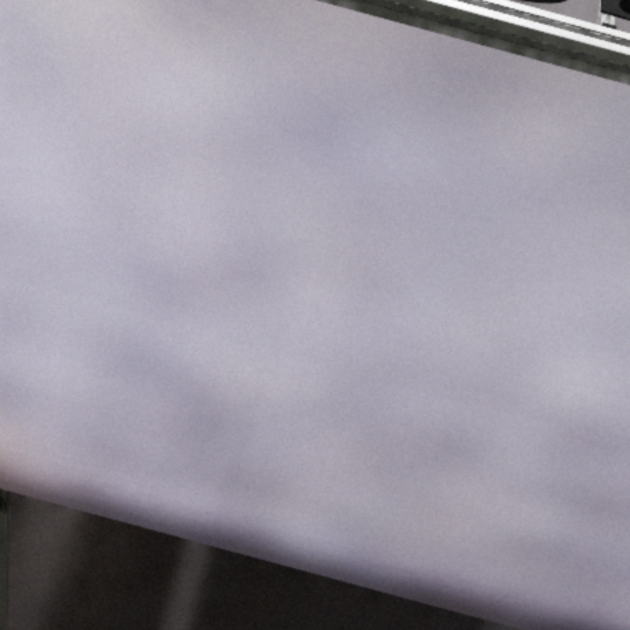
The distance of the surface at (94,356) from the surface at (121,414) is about 0.4 ft.
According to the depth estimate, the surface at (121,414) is 5.4 ft from the camera.
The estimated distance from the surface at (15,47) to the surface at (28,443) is 2.3 ft.
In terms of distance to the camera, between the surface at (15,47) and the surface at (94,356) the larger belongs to the surface at (94,356).
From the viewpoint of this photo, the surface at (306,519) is 5.8 ft away.
